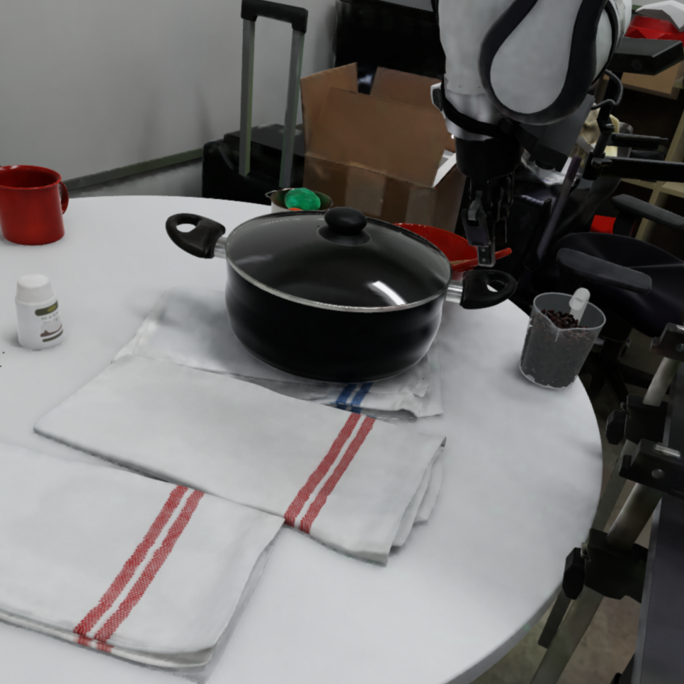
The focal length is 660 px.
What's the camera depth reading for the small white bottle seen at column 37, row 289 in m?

about 0.664 m

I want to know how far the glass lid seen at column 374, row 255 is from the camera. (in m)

about 0.677 m

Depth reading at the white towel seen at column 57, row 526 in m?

about 0.487 m

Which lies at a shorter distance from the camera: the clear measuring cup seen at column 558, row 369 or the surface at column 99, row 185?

the clear measuring cup seen at column 558, row 369

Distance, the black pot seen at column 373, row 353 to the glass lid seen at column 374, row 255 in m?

about 0.103 m

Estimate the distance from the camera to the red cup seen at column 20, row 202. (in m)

about 0.854 m

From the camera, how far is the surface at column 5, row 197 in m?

about 0.851 m

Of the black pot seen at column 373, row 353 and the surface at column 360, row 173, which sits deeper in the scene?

the surface at column 360, row 173

